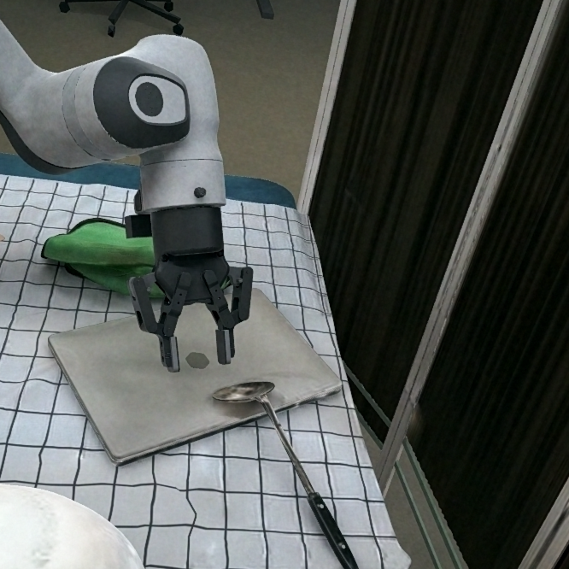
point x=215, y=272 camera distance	33.4 inches
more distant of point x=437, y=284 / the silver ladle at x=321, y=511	Point x=437, y=284
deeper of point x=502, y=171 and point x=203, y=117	Point x=502, y=171
